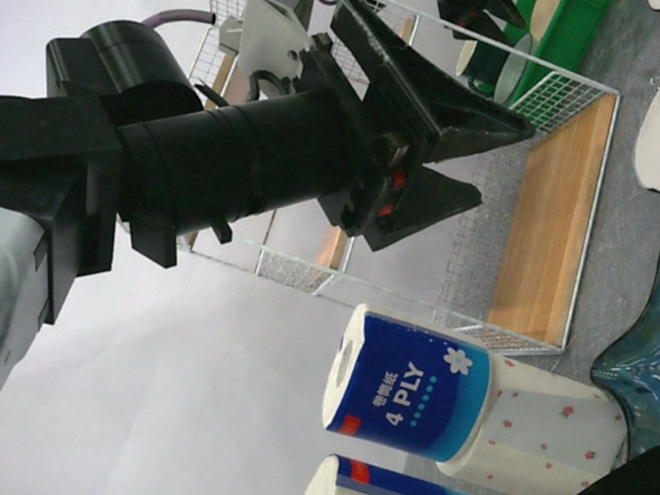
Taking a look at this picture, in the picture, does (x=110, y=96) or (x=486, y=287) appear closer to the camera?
(x=110, y=96)

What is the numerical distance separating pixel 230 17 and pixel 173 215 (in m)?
0.170

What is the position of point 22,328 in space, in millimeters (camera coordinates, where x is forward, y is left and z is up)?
(232, 112, -30)

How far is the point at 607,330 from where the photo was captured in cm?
56.1

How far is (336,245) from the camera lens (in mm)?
615

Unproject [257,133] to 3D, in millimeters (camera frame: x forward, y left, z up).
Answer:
(299, 34, 55)

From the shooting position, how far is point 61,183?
24.1 centimetres

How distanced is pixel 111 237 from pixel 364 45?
0.519ft

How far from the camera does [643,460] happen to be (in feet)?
0.759

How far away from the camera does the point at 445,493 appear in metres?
0.421

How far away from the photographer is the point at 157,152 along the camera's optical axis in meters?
0.280

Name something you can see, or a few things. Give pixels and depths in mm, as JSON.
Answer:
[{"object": "white wire shelf", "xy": [526, 351], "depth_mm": 693}, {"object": "blue wrapped paper roll", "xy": [413, 377], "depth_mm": 475}]

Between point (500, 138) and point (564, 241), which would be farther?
point (564, 241)

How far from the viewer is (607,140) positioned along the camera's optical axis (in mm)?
672

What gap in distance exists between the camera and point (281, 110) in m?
0.310

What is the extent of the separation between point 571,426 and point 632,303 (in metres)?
0.131

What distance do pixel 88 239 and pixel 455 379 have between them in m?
0.295

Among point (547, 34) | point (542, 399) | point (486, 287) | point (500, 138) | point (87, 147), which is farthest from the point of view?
point (486, 287)
